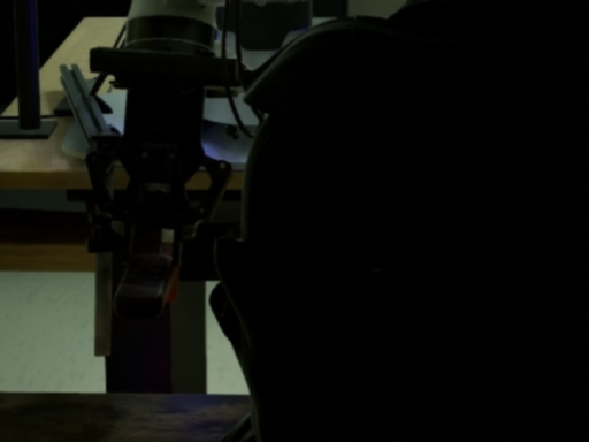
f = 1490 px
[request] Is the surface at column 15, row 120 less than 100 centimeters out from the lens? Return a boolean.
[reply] False
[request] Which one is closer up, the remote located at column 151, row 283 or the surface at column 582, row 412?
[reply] surface at column 582, row 412
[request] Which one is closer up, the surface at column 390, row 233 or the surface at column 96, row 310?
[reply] surface at column 390, row 233
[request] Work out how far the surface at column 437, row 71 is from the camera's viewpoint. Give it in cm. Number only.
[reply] 97.9
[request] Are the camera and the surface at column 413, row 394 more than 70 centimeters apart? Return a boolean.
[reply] True
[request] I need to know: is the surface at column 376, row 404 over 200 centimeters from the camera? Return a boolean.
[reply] False
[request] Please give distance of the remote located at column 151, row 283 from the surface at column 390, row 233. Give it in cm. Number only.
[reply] 40.4
